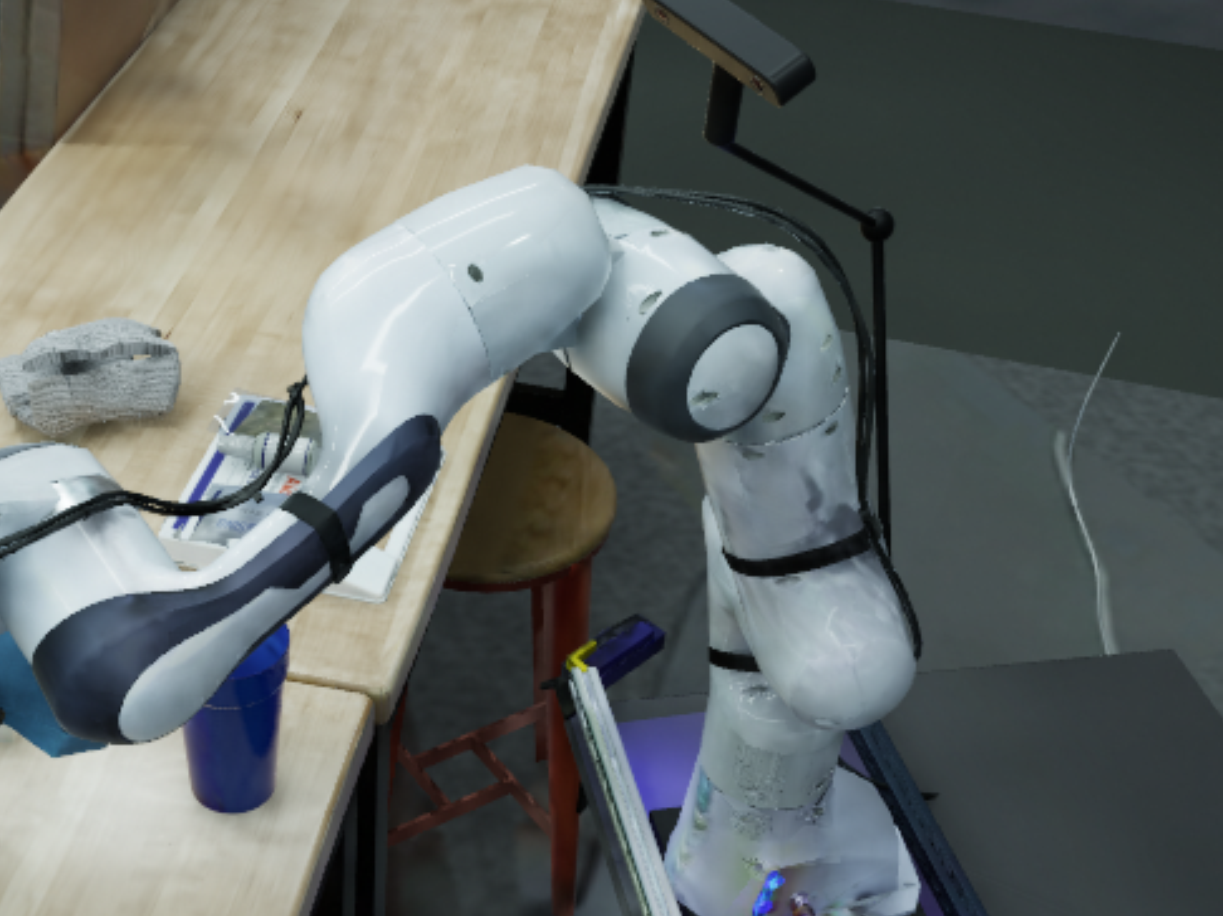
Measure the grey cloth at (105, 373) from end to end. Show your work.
Physical size ≈ 17.1 cm
Edge pixels: (2, 393), (178, 359)
Size in pixels = √((178 - 2)² + (393 - 359)²) = 179 px
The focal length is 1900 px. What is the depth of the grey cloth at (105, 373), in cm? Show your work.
Depth = focal length · physical size / size in pixels = 1900 · 17.1 / 179 = 181.5 cm
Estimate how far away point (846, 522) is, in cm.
131.9
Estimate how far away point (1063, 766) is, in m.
1.82
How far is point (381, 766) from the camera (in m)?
1.63
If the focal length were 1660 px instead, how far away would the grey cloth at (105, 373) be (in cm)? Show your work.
Depth = focal length · physical size / size in pixels = 1660 · 17.1 / 179 = 158.6 cm
